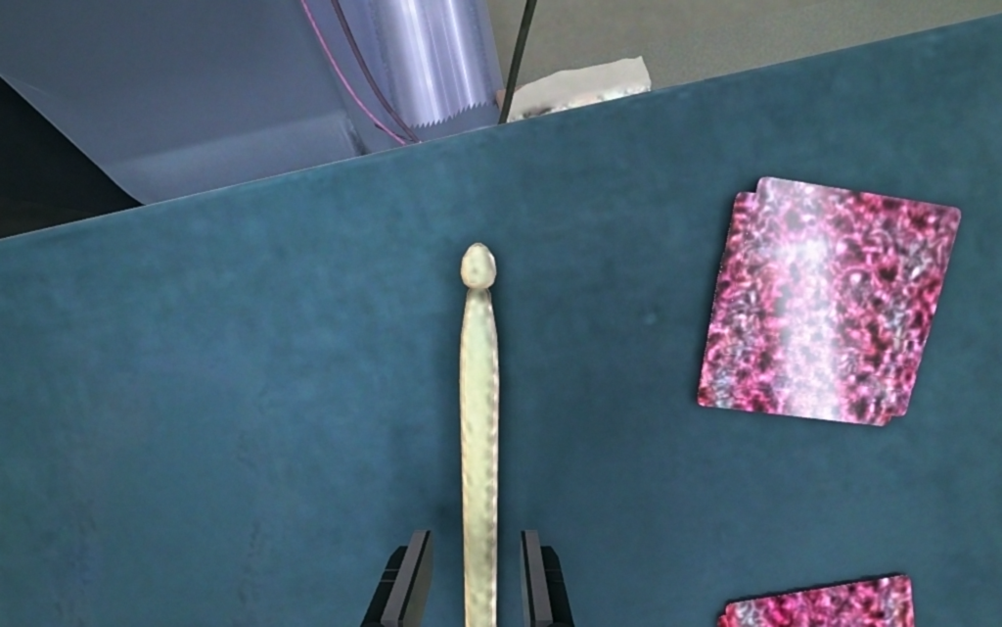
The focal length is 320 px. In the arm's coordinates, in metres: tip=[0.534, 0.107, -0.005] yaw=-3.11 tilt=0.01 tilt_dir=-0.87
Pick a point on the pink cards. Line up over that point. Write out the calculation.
Pink cards: pixel (799, 272)
Spot straight below the gripper: (476, 551)
Offset right in the picture ≈ 0.137 m
Offset up in the picture ≈ 0.115 m
Picture right, in the arm's axes = (cos(yaw), sin(yaw)) = (cos(-3.11), sin(-3.11)) = (-1.000, -0.032)
Picture up, in the arm's axes = (-sin(yaw), cos(yaw)) = (0.032, -1.000)
Move = offset right · picture right + offset up · picture up = 0.137 · (-1.000, -0.032) + 0.115 · (0.032, -1.000) = (-0.133, -0.119) m
New position = tip + move = (0.534, 0.107) + (-0.133, -0.119) = (0.401, -0.012) m
Length of the move = √((-0.133)² + (-0.119)²) = 0.178 m
Already lined up (within 0.02 m)? 0.178 ≥ 0.02, so no
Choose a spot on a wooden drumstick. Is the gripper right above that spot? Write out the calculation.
Wooden drumstick: pixel (481, 540)
Spot straight below the gripper: (476, 551)
Offset right in the picture ≈ 0.003 m
Offset up in the picture ≈ 0.005 m
Picture right, in the arm's axes = (cos(yaw), sin(yaw)) = (cos(-3.11), sin(-3.11)) = (-1.000, -0.032)
Picture up, in the arm's axes = (-sin(yaw), cos(yaw)) = (0.032, -1.000)
Move = offset right · picture right + offset up · picture up = 0.003 · (-1.000, -0.032) + 0.005 · (0.032, -1.000) = (-0.003, -0.005) m
New position = tip + move = (0.534, 0.107) + (-0.003, -0.005) = (0.531, 0.102) m
Length of the move = √((-0.003)² + (-0.005)²) = 0.006 m
Lined up (within 0.02 m)? 0.006 < 0.02, so yes
